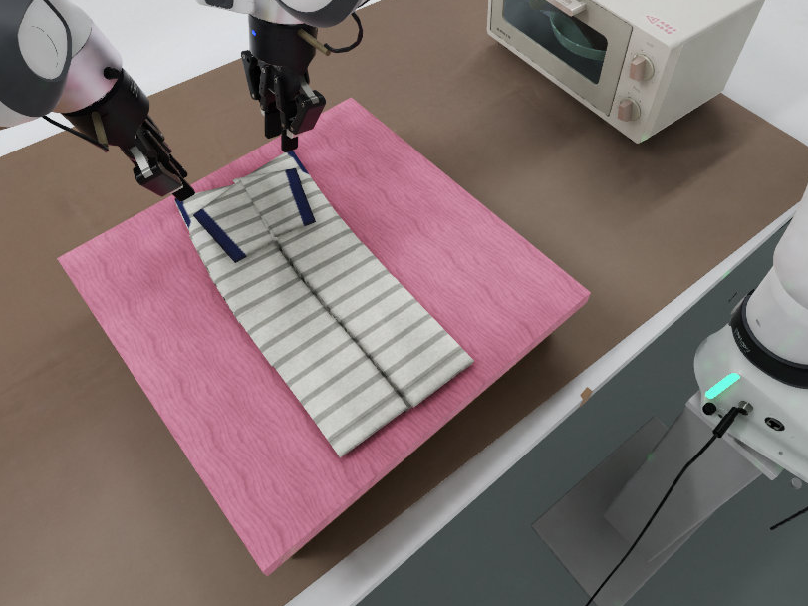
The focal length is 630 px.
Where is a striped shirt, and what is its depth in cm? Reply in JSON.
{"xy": [265, 228], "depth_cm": 75.7}
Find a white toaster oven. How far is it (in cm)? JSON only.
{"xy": [624, 0], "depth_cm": 87.7}
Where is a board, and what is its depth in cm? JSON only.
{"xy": [205, 348], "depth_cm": 67.7}
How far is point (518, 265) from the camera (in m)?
0.74
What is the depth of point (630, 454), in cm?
143.9
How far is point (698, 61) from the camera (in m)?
0.89
